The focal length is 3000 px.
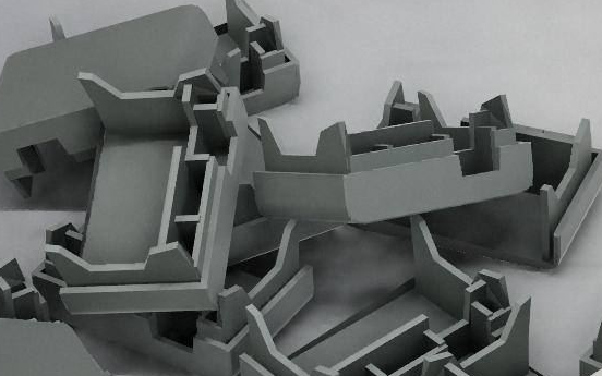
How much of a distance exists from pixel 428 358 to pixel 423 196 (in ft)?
0.109

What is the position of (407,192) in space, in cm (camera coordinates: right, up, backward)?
(1.7, -0.1, -48.4)

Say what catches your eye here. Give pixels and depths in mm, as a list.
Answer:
- gray clip-on cover [366, 176]: 479 mm

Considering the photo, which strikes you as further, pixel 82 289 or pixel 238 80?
pixel 238 80

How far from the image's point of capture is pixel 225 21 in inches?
22.36

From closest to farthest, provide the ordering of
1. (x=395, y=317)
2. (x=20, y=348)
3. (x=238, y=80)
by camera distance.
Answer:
(x=20, y=348)
(x=395, y=317)
(x=238, y=80)

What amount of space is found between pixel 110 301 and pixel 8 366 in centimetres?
3.1

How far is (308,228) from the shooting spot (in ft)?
1.666

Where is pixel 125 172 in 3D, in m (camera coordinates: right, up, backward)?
(-0.029, 0.003, -0.499)

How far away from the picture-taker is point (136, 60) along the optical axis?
513mm

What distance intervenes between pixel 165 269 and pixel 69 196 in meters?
0.059

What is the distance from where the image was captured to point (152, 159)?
500 millimetres

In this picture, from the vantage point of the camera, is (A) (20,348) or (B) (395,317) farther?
(B) (395,317)

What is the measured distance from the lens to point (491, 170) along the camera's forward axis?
1.634 feet

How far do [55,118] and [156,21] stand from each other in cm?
2.6

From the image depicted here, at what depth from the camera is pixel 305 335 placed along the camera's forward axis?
1.624 feet

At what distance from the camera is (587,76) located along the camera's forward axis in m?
0.548

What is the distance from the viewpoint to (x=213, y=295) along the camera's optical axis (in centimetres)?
47.6
